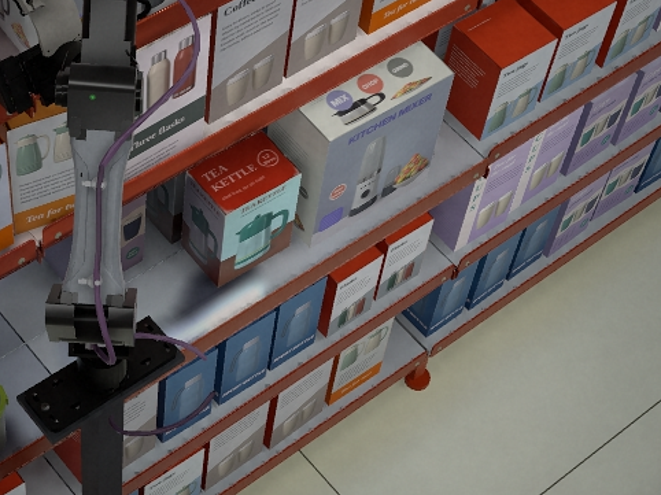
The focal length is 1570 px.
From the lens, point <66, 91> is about 156cm away.
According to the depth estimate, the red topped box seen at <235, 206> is 240cm from the camera.
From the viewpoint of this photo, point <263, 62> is 230cm away.
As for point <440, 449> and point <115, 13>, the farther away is point <440, 449>.
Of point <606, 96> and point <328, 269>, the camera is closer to point <328, 269>.
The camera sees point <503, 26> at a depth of 271cm.
